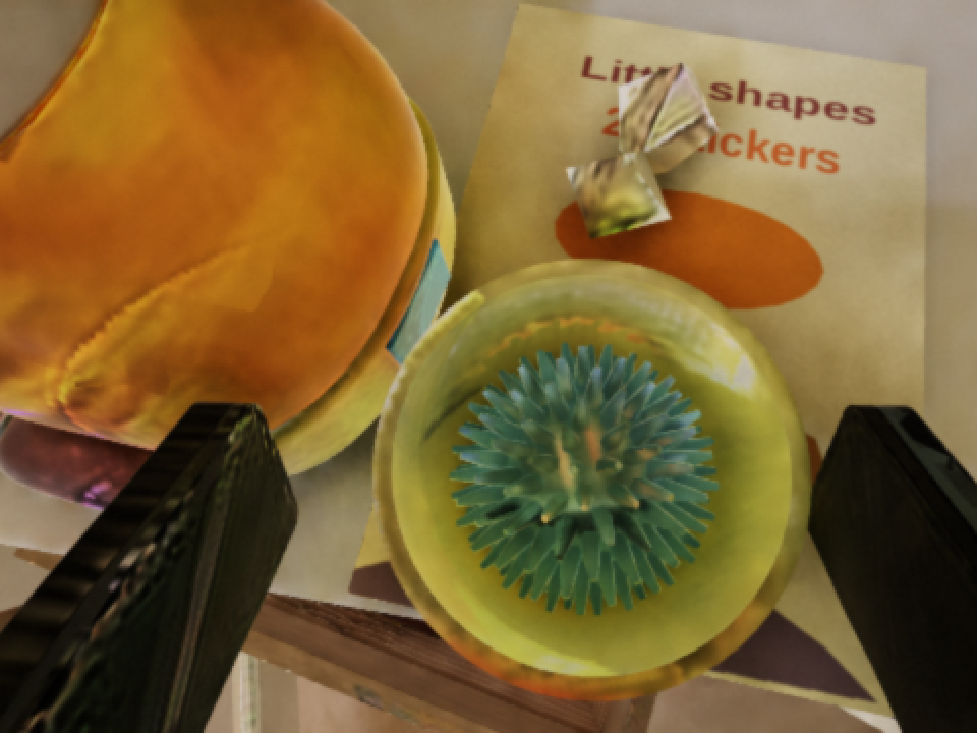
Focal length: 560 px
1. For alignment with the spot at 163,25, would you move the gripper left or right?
left
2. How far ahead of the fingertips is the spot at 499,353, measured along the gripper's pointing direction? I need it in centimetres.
2.2 centimetres
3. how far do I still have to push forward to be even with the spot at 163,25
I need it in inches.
0.9 inches
